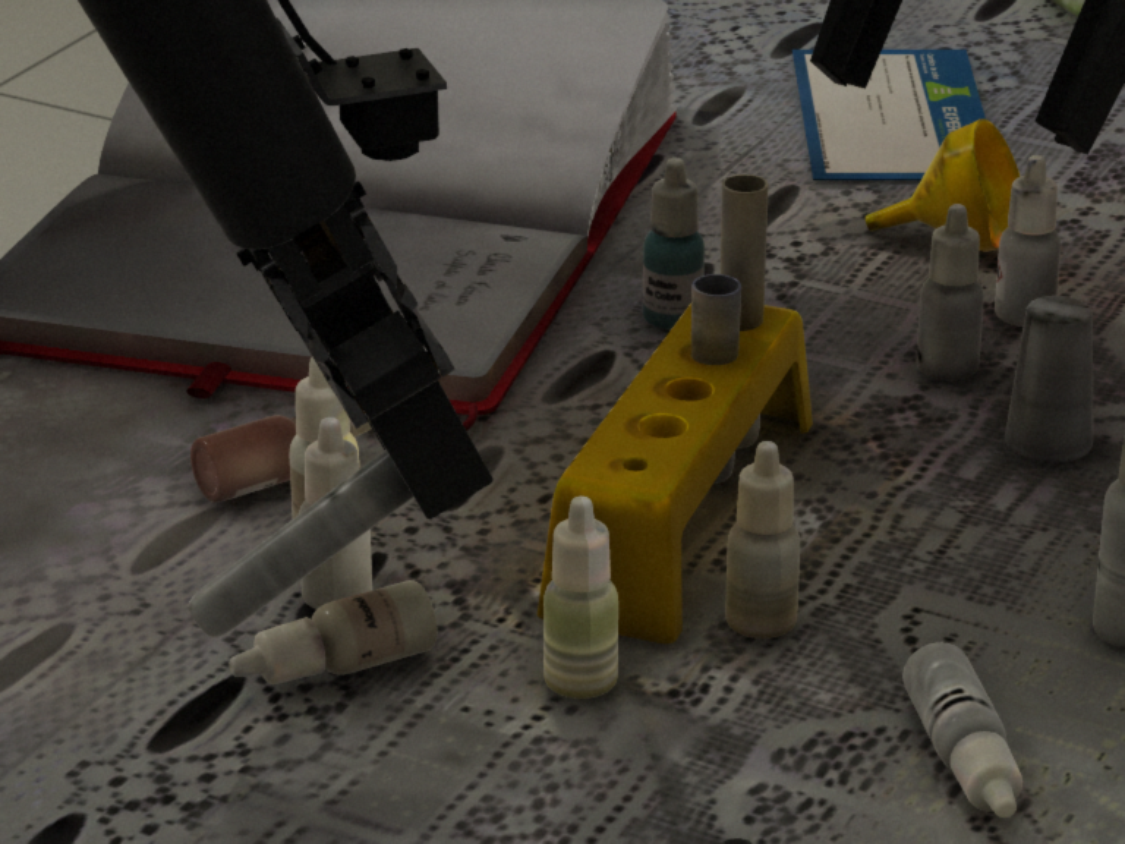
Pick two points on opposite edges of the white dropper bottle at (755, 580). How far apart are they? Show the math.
Actual size ≈ 2.3 cm
Edge pixels: (726, 580), (798, 582)
Size in the image = √((798 − 726)² + (582 − 580)²) = 72 px
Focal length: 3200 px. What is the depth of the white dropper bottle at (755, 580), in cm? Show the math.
Distance = focal length × actual size / size in the image = 3200 × 2.3 / 72 = 102.2 cm
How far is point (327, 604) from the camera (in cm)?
101.9
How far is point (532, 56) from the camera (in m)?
1.342
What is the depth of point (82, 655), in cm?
103.6
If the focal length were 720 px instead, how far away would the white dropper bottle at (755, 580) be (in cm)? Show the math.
Distance = focal length × actual size / size in the image = 720 × 2.3 / 72 = 23.0 cm
